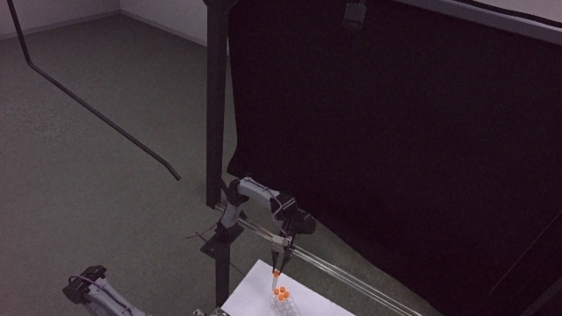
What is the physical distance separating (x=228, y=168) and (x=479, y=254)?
1781 millimetres

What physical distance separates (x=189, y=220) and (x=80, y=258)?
0.72 m

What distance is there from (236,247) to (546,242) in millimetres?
1777

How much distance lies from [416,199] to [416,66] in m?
0.71

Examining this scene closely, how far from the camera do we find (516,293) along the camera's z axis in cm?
188.9

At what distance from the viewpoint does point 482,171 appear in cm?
162.7

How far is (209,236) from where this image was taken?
2.56m

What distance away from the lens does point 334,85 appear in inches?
73.22

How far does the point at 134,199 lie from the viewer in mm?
2744

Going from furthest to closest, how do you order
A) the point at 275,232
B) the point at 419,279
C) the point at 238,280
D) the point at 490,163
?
the point at 275,232
the point at 238,280
the point at 419,279
the point at 490,163

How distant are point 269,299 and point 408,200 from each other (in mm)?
920

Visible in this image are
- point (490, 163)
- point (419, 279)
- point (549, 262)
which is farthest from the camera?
point (419, 279)

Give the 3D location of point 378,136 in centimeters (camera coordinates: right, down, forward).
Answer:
(50.9, -11.3, 188.1)

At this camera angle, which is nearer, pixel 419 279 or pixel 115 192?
pixel 419 279

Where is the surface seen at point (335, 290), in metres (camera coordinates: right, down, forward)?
(0.360, 0.873, 2.353)

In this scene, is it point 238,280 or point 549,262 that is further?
point 238,280

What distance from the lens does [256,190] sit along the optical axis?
4.382 ft

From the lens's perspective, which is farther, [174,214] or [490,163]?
[174,214]

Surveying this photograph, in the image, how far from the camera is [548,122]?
1.38 meters

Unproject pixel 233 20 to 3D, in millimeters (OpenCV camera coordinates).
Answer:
(-266, -763, 1991)

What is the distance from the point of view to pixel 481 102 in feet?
4.88

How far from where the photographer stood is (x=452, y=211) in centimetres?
181.2

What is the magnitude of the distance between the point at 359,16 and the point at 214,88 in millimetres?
1024
